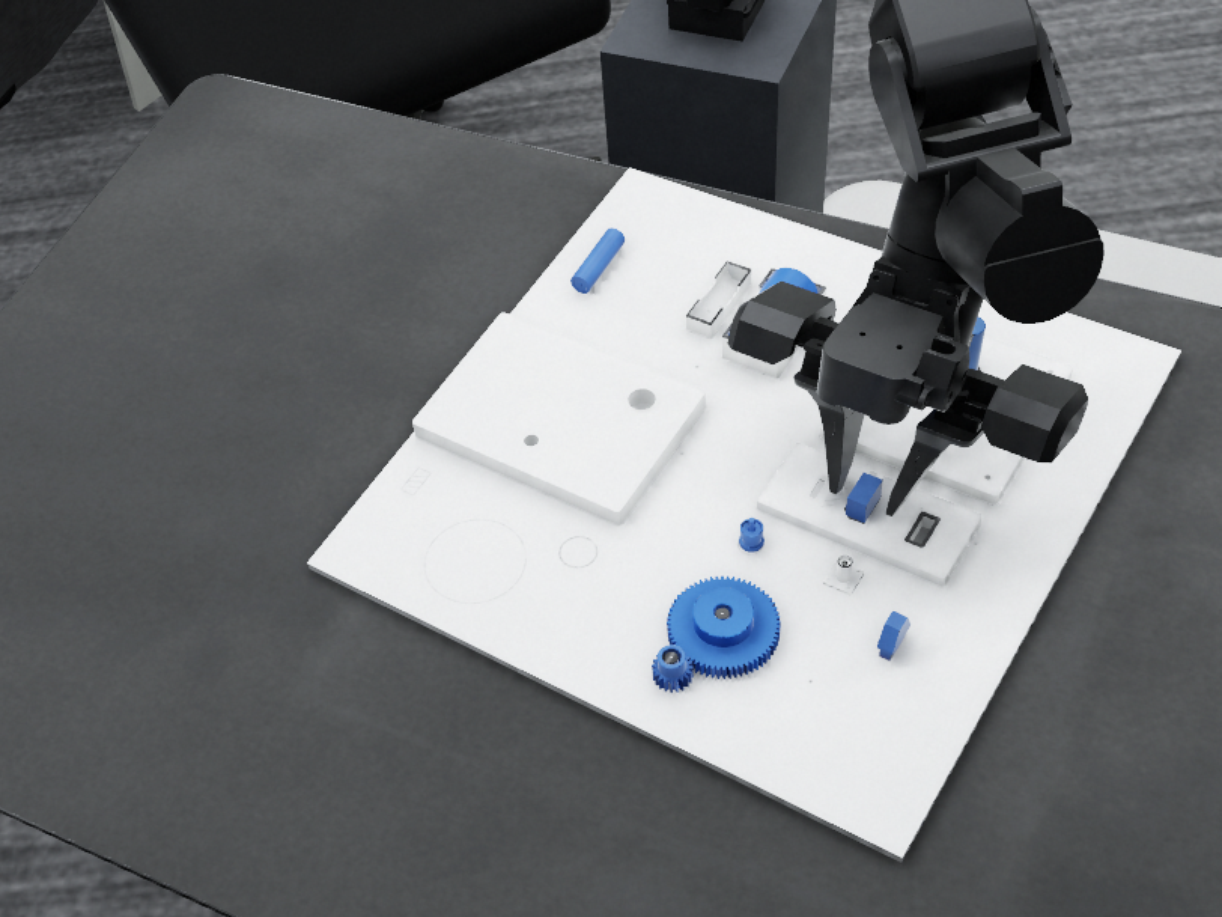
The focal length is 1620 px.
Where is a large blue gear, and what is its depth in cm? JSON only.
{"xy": [760, 622], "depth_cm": 89.6}
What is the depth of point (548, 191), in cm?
114.0
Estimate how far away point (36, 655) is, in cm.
97.3
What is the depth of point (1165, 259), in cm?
170.5
